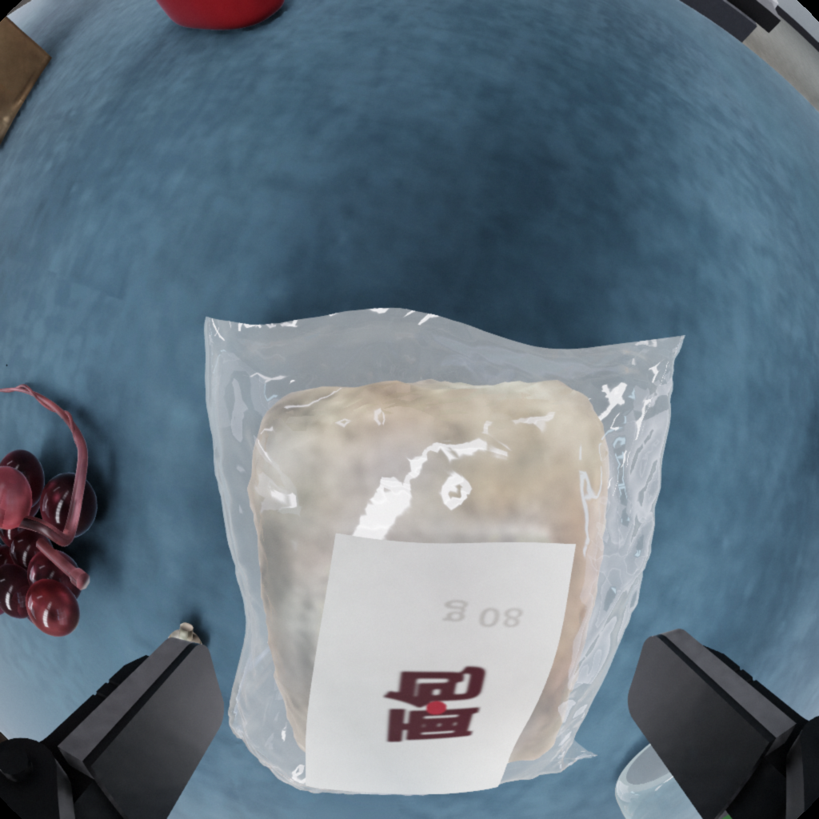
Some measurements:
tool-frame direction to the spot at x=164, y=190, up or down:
Up
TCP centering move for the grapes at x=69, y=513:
Left: 11 centimetres; up: 2 centimetres
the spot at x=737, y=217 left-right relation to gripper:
Right
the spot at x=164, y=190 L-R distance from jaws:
Left: 9 centimetres
